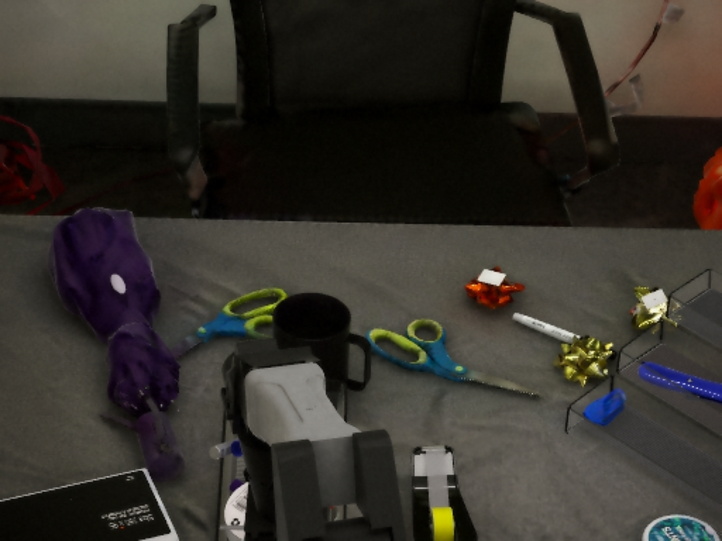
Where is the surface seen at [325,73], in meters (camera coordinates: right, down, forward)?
(-0.052, -0.282, 3.661)

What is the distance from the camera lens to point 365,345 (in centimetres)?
267.9

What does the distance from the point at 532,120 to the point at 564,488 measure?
1113 millimetres

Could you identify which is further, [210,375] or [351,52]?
[351,52]

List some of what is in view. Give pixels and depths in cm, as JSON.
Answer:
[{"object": "purple umbrella", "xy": [93, 241], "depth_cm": 282.5}, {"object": "clear tray", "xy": [697, 472], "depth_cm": 265.3}, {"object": "red bow", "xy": [495, 285], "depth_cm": 286.4}, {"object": "gold bow", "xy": [587, 354], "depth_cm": 277.9}, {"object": "scissors", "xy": [443, 367], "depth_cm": 277.9}]

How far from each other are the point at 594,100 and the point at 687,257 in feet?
1.687

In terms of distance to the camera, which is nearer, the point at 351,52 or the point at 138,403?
the point at 138,403

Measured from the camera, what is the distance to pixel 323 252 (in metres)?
2.954

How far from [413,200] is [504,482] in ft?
2.948

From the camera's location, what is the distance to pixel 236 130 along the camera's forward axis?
3.632 meters

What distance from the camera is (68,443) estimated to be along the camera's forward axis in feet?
8.776

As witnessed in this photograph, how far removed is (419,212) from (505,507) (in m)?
0.905

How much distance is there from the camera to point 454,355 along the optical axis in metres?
2.810

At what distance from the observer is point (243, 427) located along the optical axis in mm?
2171

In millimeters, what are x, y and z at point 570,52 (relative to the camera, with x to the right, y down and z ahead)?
(286, -298, 3491)

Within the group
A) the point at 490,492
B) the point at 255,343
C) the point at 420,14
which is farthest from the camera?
the point at 420,14

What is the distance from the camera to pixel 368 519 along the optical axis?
193.7 centimetres

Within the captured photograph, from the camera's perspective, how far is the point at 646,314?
2833 mm
